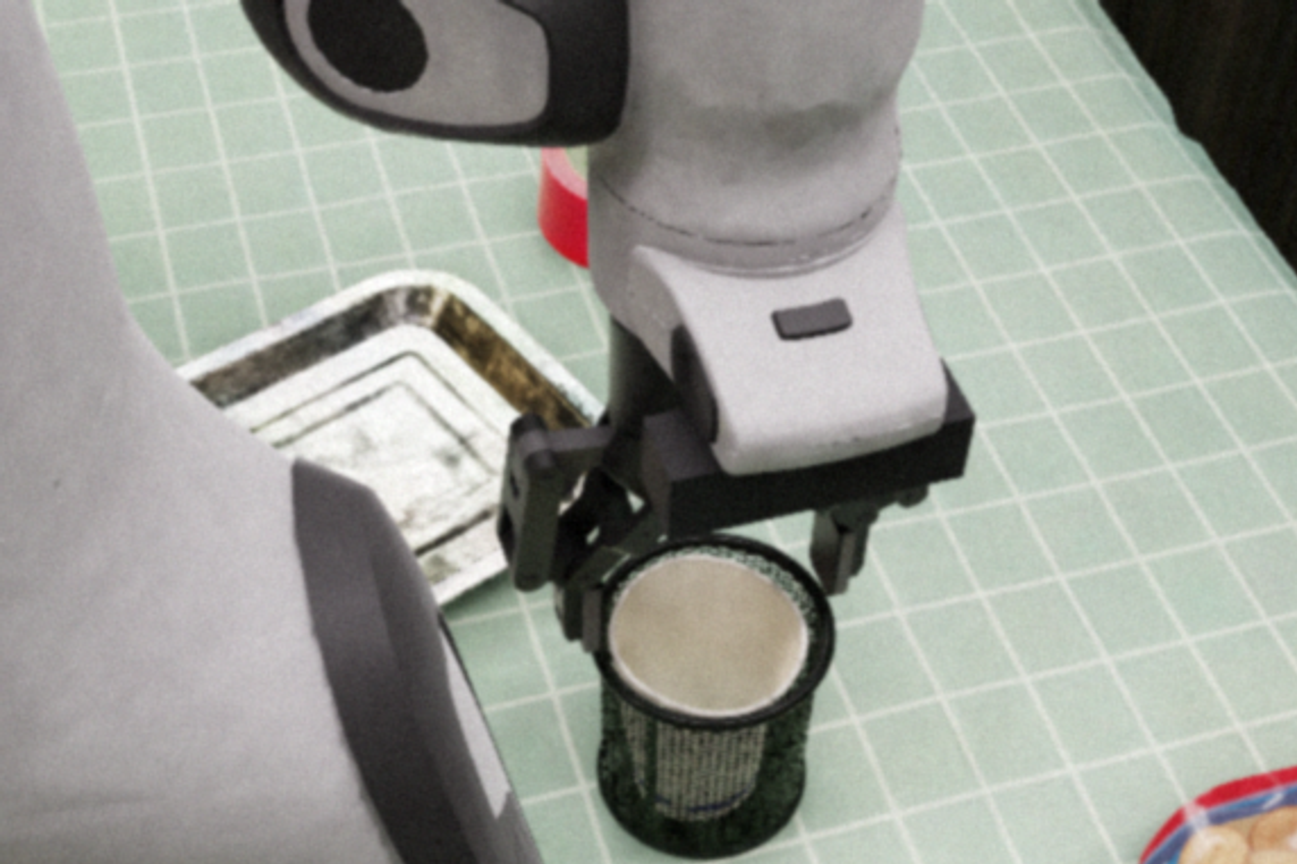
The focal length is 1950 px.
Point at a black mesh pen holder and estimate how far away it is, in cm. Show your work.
Location: (767, 810)
Opposite edges: (680, 859), (732, 535)
Size in the image = √((732 − 680)² + (859 − 535)²) = 328 px
Physical size ≈ 12.8 cm
Depth = focal length × physical size ÷ size in the image = 1950 × 12.8 ÷ 328 = 76.1 cm
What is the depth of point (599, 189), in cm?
53.6
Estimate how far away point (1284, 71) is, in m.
1.519
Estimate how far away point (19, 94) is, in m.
0.208
